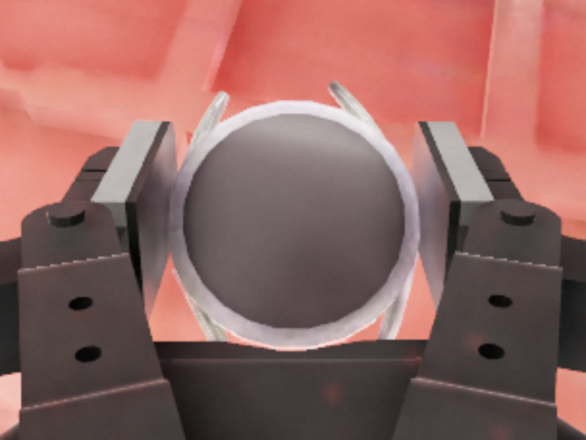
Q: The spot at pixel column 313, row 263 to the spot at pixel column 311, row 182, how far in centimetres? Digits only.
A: 1.5
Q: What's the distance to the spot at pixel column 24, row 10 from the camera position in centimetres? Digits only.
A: 29.8
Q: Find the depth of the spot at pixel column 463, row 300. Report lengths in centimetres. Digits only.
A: 8.6
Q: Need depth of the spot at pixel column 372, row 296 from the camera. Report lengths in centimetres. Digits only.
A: 14.7
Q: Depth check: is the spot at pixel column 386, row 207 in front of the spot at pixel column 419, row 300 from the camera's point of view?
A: yep
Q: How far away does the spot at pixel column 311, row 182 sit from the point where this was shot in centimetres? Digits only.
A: 15.2
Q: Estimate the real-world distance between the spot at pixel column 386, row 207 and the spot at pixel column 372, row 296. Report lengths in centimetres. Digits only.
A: 1.6
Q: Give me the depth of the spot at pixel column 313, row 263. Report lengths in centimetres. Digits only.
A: 14.8
